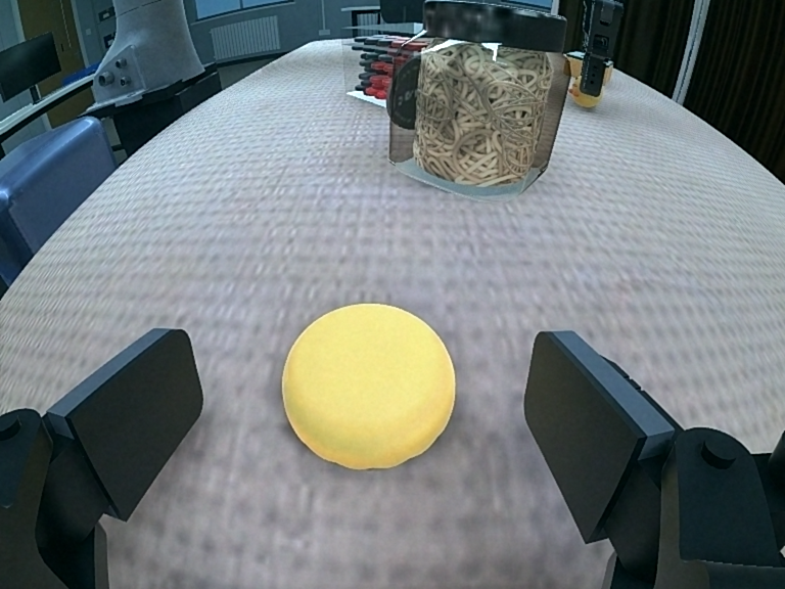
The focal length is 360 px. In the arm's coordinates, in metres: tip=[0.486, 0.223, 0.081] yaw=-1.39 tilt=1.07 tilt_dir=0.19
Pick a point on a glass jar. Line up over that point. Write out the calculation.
Glass jar: pixel (515, 97)
Where the gripper would land: (359, 388)
Gap right in the image ≈ 0.056 m
Gap up in the image ≈ 0.099 m
Image right, in the arm's axes = (cos(yaw), sin(yaw)) = (cos(-1.39), sin(-1.39)) = (0.180, -0.984)
Image up, in the arm's axes = (-sin(yaw), cos(yaw)) = (0.984, 0.180)
Move = gap right * image right + gap up * image up = 0.056 * (0.180, -0.984) + 0.099 * (0.984, 0.180) = (0.107, -0.037) m
Target = tip + move = (0.486, 0.223) + (0.107, -0.037) = (0.593, 0.186) m
Length of the move = sqrt(0.107^2 + (-0.037)^2) = 0.113 m
Already lined up (within 0.02 m)? 0.113 >= 0.02, so no
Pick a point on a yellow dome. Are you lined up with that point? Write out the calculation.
Yellow dome: pixel (347, 366)
Where the gripper would land: (359, 388)
Gap right in the image ≈ -0.003 m
Gap up in the image ≈ 0.007 m
Image right, in the arm's axes = (cos(yaw), sin(yaw)) = (cos(-1.39), sin(-1.39)) = (0.180, -0.984)
Image up, in the arm's axes = (-sin(yaw), cos(yaw)) = (0.984, 0.180)
Move = gap right * image right + gap up * image up = -0.003 * (0.180, -0.984) + 0.007 * (0.984, 0.180) = (0.006, 0.004) m
Target = tip + move = (0.486, 0.223) + (0.006, 0.004) = (0.492, 0.227) m
Length of the move = sqrt(0.006^2 + 0.004^2) = 0.007 m
Lined up (within 0.02 m)? 0.007 < 0.02, so yes
